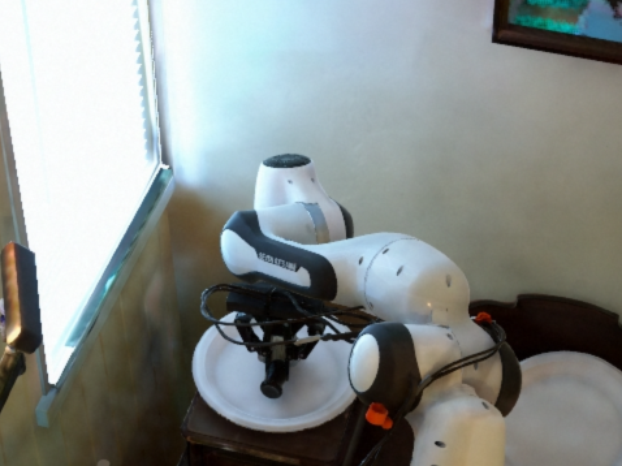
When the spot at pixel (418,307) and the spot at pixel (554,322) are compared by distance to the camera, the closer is the spot at pixel (418,307).
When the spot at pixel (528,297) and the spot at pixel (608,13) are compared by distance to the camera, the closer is the spot at pixel (608,13).
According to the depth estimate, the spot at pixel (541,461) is 2.7 m from the camera.
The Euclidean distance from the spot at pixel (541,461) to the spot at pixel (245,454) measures 0.4 m.
